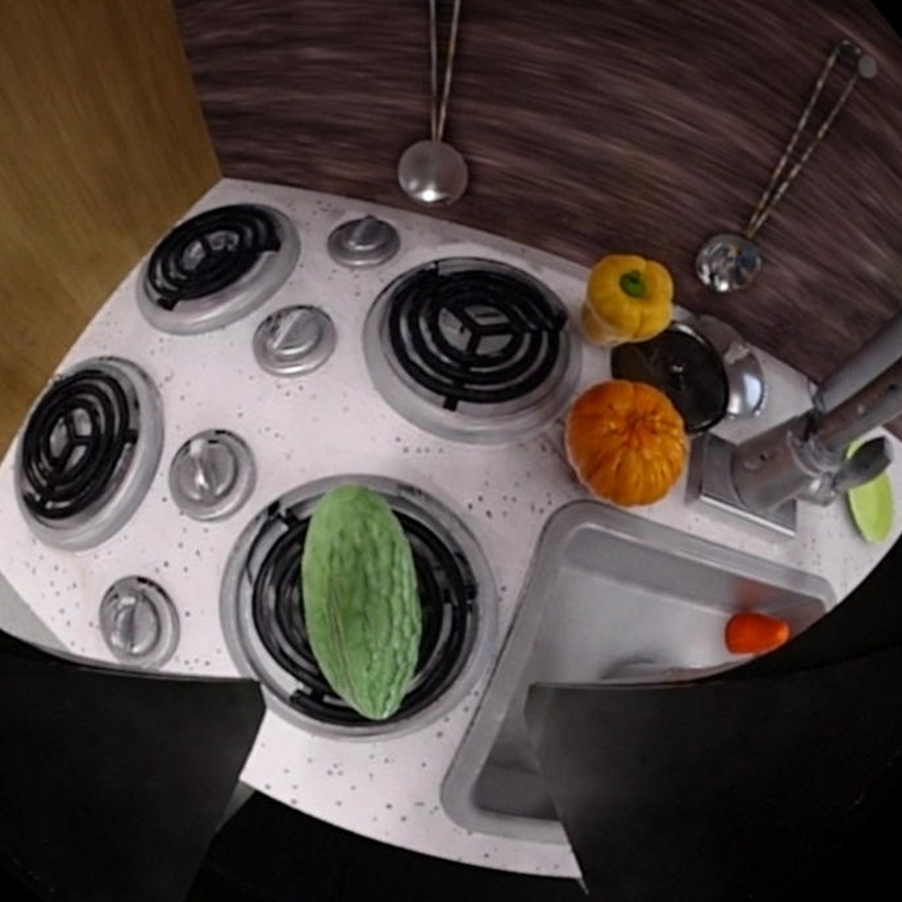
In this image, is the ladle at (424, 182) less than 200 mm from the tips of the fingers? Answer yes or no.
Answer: No
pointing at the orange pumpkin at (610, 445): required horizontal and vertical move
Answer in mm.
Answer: Right by 93 mm, up by 41 mm
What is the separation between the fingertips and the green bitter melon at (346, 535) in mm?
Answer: 65 mm
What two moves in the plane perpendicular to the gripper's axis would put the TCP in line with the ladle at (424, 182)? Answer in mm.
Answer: Right by 13 mm, up by 200 mm
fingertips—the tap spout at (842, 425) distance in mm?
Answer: 216 mm
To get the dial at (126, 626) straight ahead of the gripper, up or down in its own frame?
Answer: Down
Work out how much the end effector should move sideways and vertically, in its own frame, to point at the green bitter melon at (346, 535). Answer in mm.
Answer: Left by 18 mm, up by 18 mm
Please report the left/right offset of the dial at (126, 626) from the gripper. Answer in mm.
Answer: Left by 135 mm
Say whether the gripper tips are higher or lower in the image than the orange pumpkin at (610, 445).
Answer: Lower
